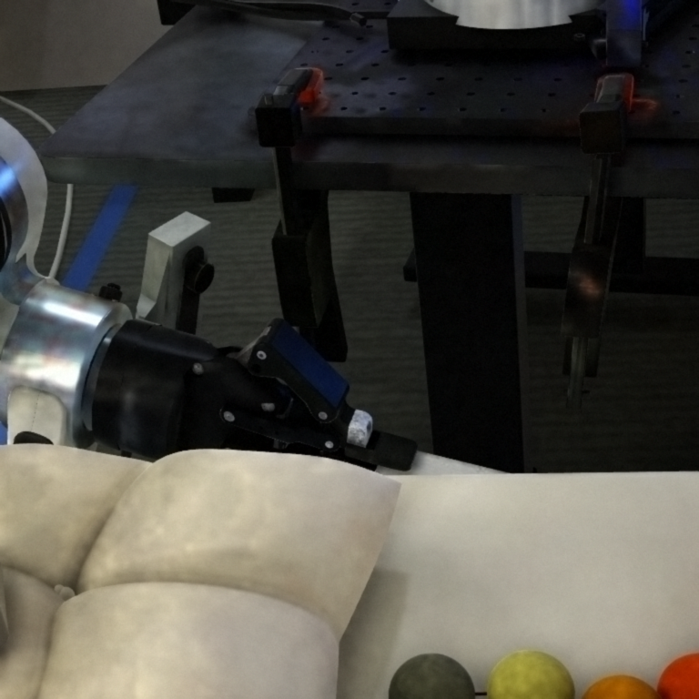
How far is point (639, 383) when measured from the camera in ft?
6.161

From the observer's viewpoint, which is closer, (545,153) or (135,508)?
(135,508)

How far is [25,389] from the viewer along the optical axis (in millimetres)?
732

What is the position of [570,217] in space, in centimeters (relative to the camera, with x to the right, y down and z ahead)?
(38.2, -22.9, 232.2)

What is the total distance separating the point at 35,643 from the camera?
0.409 m

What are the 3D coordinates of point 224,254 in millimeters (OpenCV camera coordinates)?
(-219, -166, 2342)

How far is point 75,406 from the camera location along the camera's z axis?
0.734 m

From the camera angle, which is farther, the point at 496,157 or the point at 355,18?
the point at 355,18

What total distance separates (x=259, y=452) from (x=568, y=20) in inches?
19.86

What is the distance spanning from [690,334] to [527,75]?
118.1cm

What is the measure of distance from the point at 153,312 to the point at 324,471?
356 mm

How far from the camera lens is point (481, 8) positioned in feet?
2.884

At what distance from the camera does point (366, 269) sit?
224.0 cm

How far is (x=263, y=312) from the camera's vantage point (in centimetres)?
215.7

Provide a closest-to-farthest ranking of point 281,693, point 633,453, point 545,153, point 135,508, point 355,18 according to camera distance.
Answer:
point 281,693 → point 135,508 → point 545,153 → point 355,18 → point 633,453

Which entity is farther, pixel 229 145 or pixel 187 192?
pixel 187 192

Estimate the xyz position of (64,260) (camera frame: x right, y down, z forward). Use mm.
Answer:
(-508, -158, 2387)

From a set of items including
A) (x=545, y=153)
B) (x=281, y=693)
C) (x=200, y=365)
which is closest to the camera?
(x=281, y=693)

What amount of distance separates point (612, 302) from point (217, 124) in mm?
1289

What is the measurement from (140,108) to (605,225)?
1.093 ft

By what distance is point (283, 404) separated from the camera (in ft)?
2.426

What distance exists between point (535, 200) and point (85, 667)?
2.075 meters

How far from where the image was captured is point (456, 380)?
1036 mm
